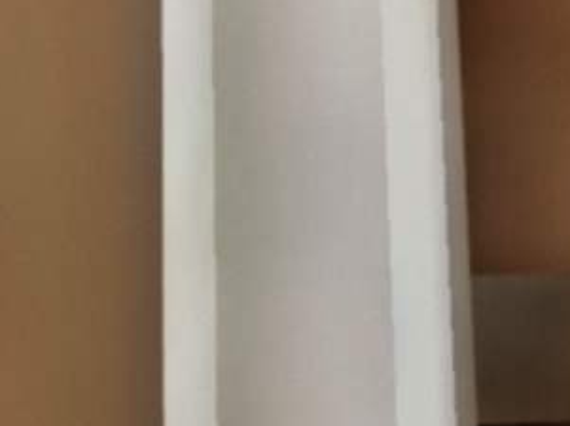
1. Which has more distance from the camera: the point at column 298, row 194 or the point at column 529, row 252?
The point at column 529, row 252
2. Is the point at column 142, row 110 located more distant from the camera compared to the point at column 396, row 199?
Yep
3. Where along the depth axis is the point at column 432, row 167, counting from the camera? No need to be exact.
0.09 m
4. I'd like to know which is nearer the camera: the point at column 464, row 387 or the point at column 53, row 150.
The point at column 464, row 387
